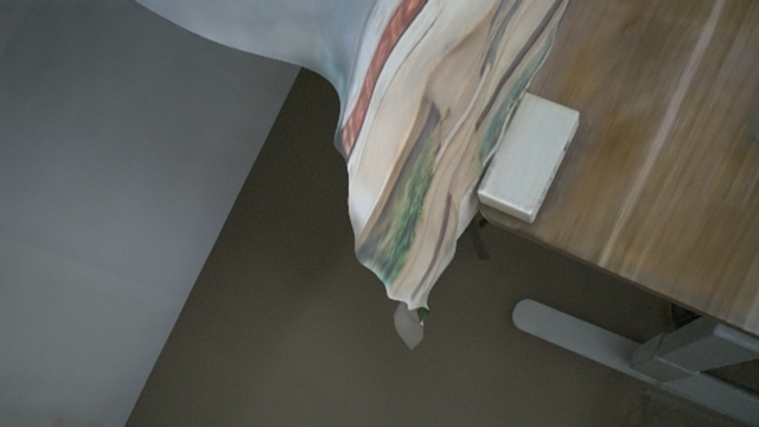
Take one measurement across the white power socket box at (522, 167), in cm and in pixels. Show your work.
True size ≈ 14.4 cm
Endpoints: (502, 211), (554, 102)
Size in pixels = √((554 − 502)² + (211 − 102)²) = 121 px
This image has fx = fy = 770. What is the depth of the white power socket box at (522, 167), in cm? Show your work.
Depth = focal length × true size ÷ size in pixels = 770 × 14.4 ÷ 121 = 91.6 cm
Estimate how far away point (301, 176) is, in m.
1.96
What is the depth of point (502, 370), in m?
1.75
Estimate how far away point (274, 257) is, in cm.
191.8
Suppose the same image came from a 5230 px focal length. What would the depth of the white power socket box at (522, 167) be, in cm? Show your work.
Depth = focal length × true size ÷ size in pixels = 5230 × 14.4 ÷ 121 = 622.4 cm
